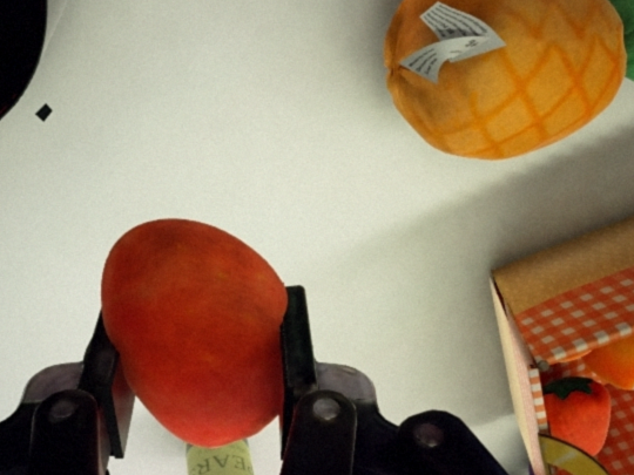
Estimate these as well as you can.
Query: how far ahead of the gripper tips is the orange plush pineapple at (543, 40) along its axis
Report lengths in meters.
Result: 0.117 m
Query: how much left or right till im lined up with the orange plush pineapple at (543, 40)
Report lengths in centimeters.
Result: right by 12.0 cm
